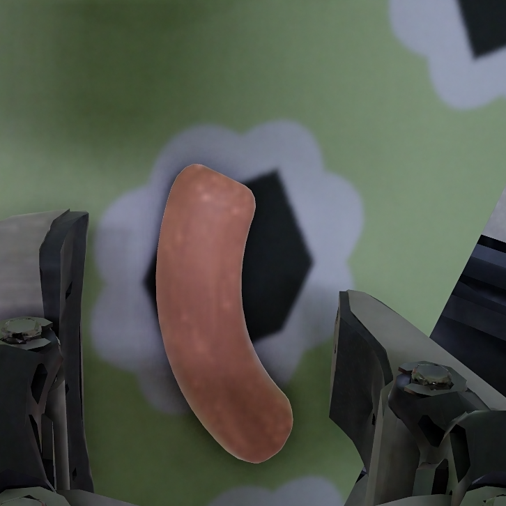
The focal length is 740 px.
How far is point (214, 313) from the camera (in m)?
0.15
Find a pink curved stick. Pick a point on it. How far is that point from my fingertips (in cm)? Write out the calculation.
Where the fingertips would meet: at (209, 311), depth ≈ 14.9 cm
Pink curved stick: at (224, 380), depth ≈ 15.8 cm
Forward = object depth − fingertip depth = 15.8 − 14.9 = 0.9 cm
Right of the fingertips ≈ 0.4 cm
Down from the fingertips ≈ 1.5 cm
Distance = √(forward² + right² + down²) = √(0.9² + 0.4² + 1.5²) = 1.8 cm
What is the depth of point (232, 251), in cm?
15.3
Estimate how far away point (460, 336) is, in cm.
58.3
